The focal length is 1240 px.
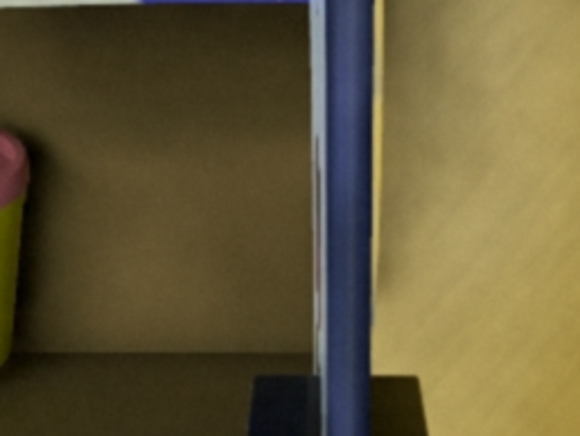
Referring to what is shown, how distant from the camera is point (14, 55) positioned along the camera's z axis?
1.041 feet

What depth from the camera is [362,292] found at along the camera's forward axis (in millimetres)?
86

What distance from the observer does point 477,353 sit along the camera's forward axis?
350 millimetres

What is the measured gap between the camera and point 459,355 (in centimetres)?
35.1

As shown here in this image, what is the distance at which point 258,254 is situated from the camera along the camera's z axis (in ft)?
1.078

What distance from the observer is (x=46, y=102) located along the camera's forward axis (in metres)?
0.321

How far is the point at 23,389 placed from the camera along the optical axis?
318mm

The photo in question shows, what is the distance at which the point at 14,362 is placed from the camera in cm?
33.6

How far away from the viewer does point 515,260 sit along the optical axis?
0.341m
